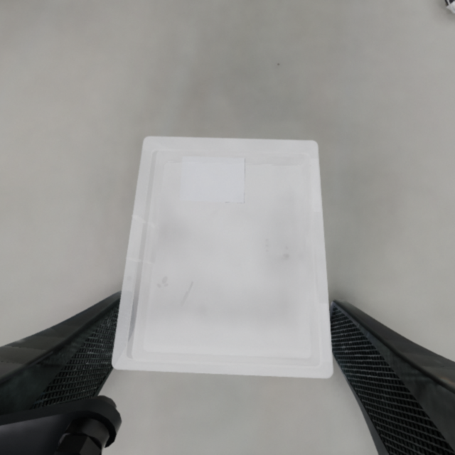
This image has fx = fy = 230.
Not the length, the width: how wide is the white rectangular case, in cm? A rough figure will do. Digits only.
9
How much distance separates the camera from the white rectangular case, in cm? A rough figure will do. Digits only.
11
